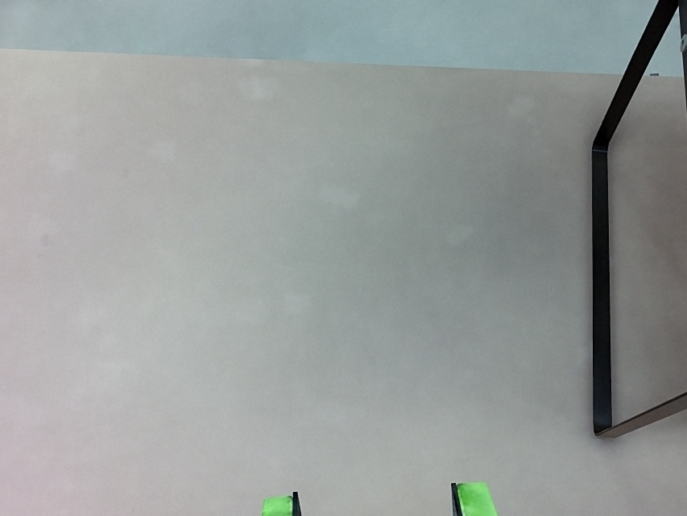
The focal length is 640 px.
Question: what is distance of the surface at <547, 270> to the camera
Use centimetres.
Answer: ~42.3 centimetres.

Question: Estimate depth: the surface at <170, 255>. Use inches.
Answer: ~17.9 inches.

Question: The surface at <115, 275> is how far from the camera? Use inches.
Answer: ~17.8 inches.

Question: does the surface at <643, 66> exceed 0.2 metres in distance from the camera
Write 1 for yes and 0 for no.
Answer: 1

